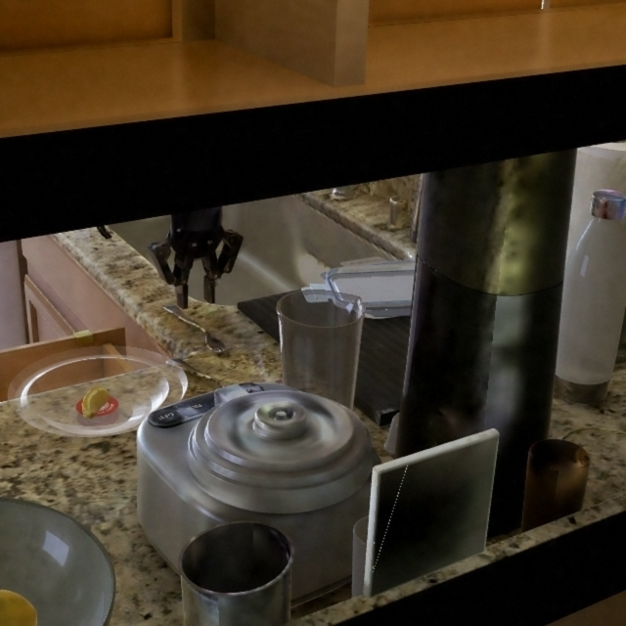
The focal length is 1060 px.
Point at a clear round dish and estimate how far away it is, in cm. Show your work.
Pixel: (128, 386)
Endpoints: (8, 398), (187, 383)
Size in the image = √((187 - 8)² + (398 - 383)²) = 180 px
Physical size ≈ 22.1 cm
Distance from the camera = focal length × physical size / size in the image = 1060 × 22.1 / 180 = 130.1 cm
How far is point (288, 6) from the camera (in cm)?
80.9
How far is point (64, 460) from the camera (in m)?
1.243
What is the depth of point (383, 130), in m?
0.695
